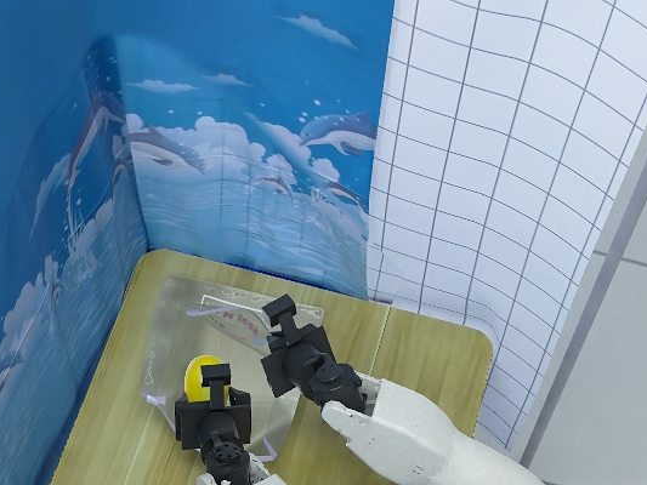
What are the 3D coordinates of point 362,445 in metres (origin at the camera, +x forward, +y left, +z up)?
(1.778, -0.051, -0.268)

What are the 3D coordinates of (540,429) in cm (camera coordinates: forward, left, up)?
(243.3, -39.3, -33.9)

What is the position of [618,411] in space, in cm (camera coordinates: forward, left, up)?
(293.9, -64.5, -37.0)

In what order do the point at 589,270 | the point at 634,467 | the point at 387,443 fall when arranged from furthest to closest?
the point at 589,270 → the point at 634,467 → the point at 387,443

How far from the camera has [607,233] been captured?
3.18 meters

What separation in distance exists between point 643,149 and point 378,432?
1.77 metres

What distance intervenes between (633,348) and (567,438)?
277 millimetres

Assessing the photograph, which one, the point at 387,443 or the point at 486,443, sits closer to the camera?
the point at 387,443

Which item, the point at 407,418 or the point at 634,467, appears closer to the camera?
the point at 407,418

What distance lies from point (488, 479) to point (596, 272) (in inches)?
55.99

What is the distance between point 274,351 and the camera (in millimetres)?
1899

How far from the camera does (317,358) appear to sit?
1824 mm

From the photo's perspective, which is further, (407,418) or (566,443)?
(566,443)

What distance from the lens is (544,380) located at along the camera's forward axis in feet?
9.75

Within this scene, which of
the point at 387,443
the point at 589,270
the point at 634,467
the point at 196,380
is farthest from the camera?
the point at 589,270

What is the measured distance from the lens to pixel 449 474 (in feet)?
5.84

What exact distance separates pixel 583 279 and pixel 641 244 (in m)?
0.18

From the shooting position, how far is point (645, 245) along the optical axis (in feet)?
10.38

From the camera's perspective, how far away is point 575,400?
2.95 metres

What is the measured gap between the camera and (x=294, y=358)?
186.7cm

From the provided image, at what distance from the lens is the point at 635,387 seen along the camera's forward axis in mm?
2971

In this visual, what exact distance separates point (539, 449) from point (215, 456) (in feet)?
3.95

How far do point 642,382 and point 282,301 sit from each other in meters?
1.37
